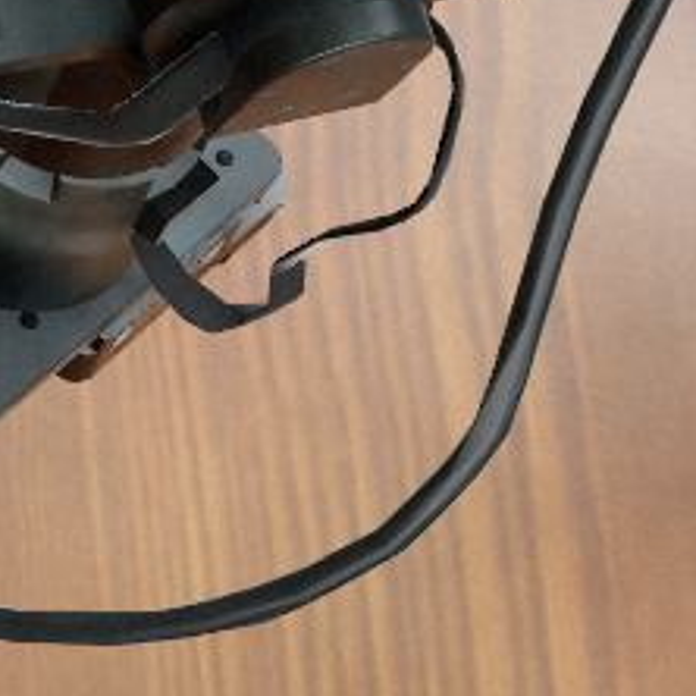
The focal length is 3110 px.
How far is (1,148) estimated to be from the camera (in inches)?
22.32

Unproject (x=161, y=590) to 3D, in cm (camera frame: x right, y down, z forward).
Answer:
(-5.1, 6.6, 84.9)

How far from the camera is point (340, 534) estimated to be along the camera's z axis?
2.855ft

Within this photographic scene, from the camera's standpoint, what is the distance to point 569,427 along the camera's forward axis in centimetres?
90.1

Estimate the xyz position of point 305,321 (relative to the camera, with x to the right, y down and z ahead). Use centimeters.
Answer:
(-1.2, -0.8, 88.2)

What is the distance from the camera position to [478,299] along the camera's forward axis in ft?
2.958

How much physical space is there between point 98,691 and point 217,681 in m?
0.034

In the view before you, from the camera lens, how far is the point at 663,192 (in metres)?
0.930

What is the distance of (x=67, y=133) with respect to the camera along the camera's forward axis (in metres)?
0.498

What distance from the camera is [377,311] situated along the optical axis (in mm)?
890

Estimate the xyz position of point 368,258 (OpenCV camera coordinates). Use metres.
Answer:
(0.006, -0.026, 0.893)

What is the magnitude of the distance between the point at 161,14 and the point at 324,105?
0.039 metres

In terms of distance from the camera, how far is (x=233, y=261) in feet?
2.885

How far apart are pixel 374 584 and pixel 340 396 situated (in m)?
0.054

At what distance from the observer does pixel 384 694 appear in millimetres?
863
